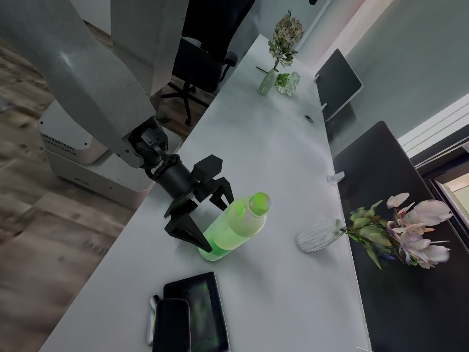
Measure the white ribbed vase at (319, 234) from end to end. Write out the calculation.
True size ≈ 12.9 cm
Edges: (297, 244), (345, 225)
Apparent size = √((345 − 297)² + (244 − 225)²) = 52 px
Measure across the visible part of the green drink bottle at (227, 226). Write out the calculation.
True size ≈ 6.0 cm
Edges: (218, 216), (242, 243)
Apparent size = √((242 − 218)² + (243 − 216)²) = 36 px
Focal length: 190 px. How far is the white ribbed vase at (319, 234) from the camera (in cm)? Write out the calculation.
Distance from the camera = focal length × true size / apparent size = 190 × 12.9 / 52 = 47.1 cm
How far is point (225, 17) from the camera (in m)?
1.537
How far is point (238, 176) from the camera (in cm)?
57.5
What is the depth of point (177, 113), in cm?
176.8
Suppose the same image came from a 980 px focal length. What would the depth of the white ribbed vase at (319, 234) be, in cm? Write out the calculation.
Distance from the camera = focal length × true size / apparent size = 980 × 12.9 / 52 = 243.1 cm
